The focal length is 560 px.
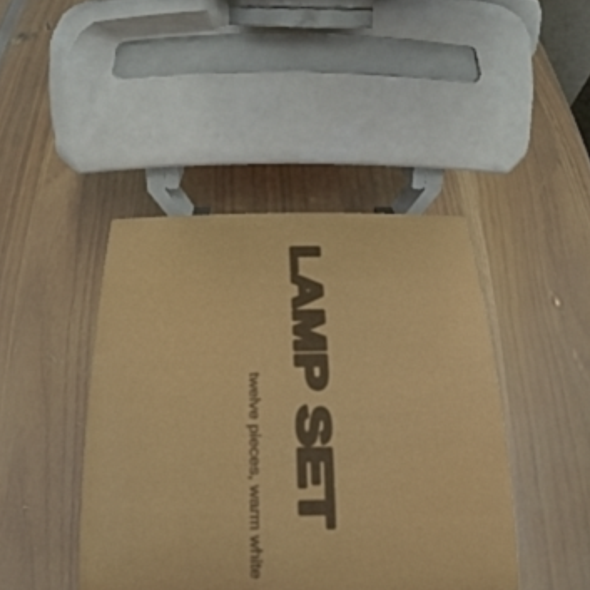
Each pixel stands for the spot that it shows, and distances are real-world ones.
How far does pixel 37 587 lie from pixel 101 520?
118 mm

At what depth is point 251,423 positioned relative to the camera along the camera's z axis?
18.2 centimetres

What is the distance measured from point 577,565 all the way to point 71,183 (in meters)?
0.38

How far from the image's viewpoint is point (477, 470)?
0.18m

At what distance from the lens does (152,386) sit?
0.19 metres

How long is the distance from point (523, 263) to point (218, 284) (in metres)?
0.21

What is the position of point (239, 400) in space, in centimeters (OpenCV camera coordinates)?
(-1.9, 3.6, 18.6)

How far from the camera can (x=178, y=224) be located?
22.3cm

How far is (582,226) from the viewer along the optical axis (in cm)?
34.9

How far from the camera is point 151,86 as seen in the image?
0.20 metres

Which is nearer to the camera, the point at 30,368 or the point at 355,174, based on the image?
the point at 30,368

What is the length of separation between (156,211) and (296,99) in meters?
0.15

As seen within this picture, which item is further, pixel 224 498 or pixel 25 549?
pixel 25 549

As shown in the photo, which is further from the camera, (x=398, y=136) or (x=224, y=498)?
(x=398, y=136)

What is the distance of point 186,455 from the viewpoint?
6.92 inches

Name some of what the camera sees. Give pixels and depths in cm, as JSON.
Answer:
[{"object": "cardboard box", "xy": [244, 485], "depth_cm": 17.2}]

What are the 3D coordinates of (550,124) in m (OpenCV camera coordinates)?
(0.198, -0.138, 0.391)

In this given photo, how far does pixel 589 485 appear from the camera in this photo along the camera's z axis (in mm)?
272
